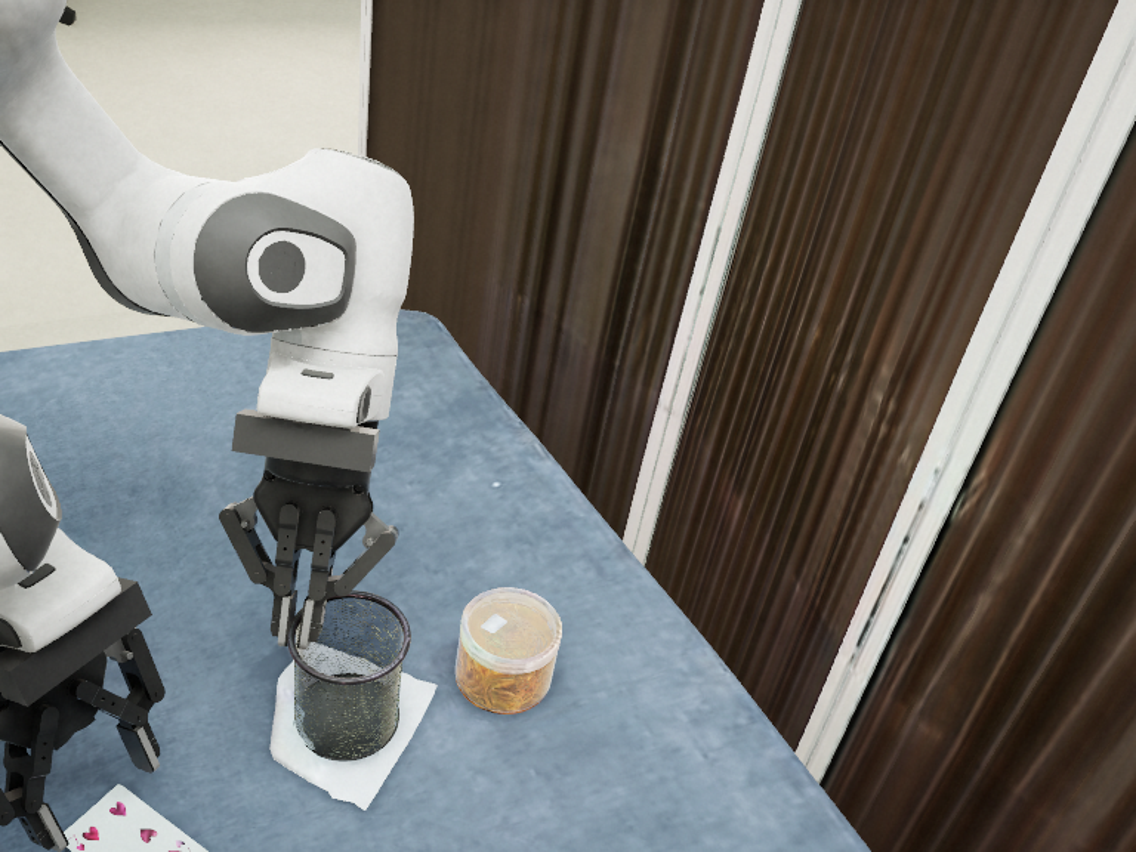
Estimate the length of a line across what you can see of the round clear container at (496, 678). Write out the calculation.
Actual span ≈ 7.8 cm
Edge pixels: (455, 672), (549, 686)
Apparent span = √((549 - 455)² + (686 - 672)²) = 95 px
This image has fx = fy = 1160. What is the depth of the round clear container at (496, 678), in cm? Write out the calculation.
Depth = focal length · actual span / apparent span = 1160 · 7.8 / 95 = 95.2 cm
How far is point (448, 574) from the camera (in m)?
1.048
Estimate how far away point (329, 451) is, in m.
0.753
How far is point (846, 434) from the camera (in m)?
1.163
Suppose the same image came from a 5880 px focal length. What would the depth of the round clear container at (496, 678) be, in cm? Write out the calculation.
Depth = focal length · actual span / apparent span = 5880 · 7.8 / 95 = 482.8 cm
